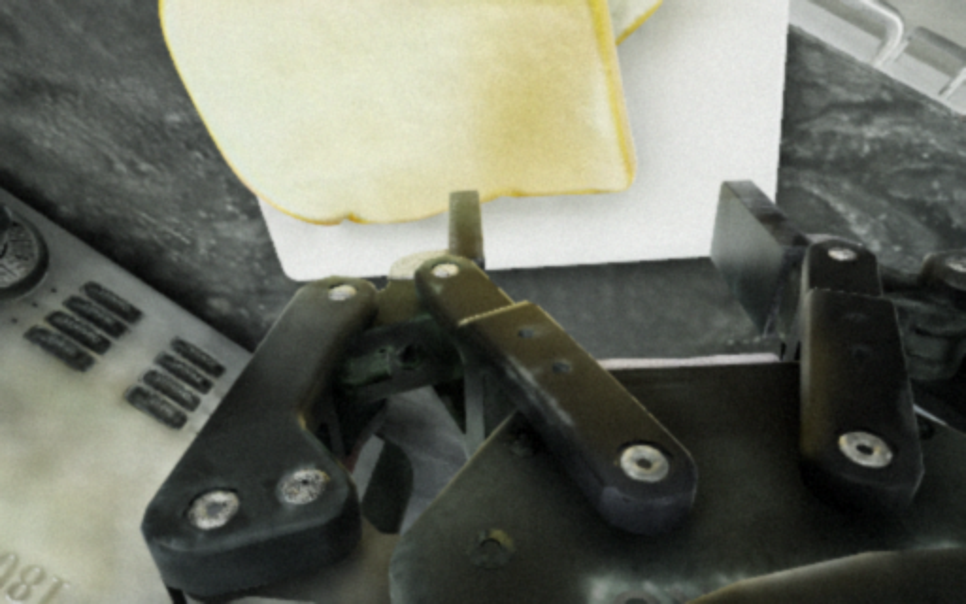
can u tell if the surface at (751, 104) is left or right of gripper
Answer:
Right
How far is the surface at (578, 153) from my fingertips? A rough figure will do.
Answer:
0.04 m
how much do we shift the wrist sideways to center the fingers on the surface at (314, 114)
A rough figure will do.
Answer:
0.08 m left
How far is the surface at (751, 104) beyond where the jaws currently end, along the gripper axis? A rough figure will do.
Answer:
0.05 m
Would the surface at (314, 114) remain out ahead of the end effector after it moves 0.1 m forward? (Y/N)
Answer:
N
